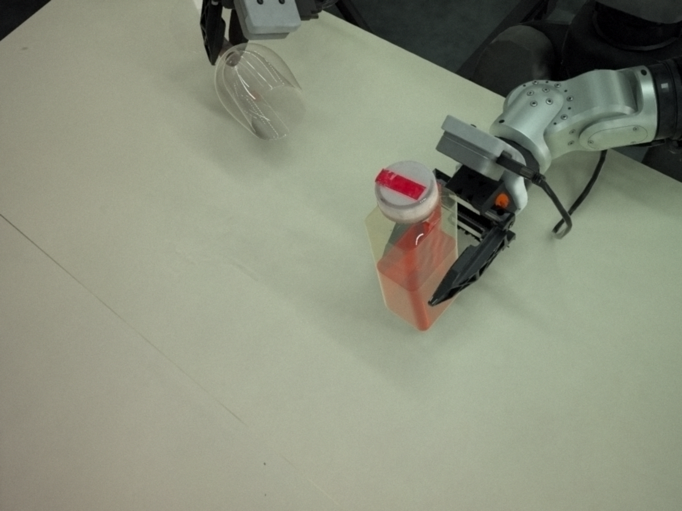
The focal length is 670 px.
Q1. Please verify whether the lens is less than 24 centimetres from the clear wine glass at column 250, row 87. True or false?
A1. False.

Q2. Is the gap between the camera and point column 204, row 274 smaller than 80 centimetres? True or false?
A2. True.

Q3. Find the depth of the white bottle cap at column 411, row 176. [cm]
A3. About 42.3 centimetres.

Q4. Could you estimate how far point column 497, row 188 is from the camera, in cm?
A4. About 50.2 centimetres.

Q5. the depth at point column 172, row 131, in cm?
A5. About 70.1 centimetres.

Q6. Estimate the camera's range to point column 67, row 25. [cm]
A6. About 80.9 centimetres.

